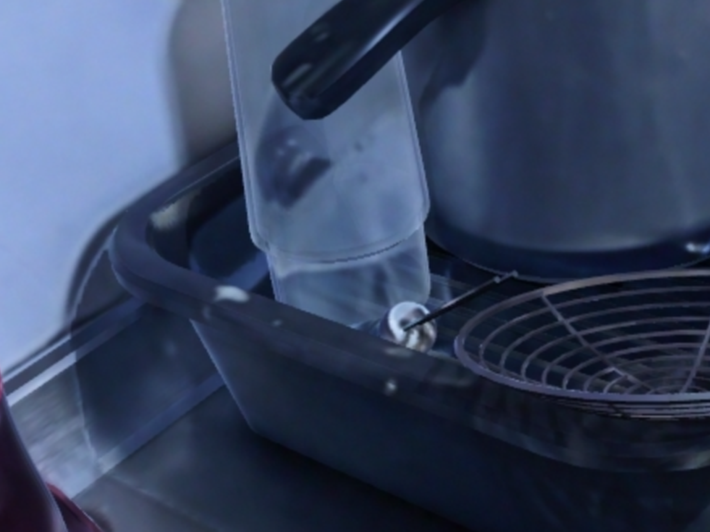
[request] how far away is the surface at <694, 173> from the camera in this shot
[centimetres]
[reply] 53.5
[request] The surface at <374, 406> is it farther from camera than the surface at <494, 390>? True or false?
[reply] True
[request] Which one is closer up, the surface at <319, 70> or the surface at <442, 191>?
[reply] surface at <319, 70>
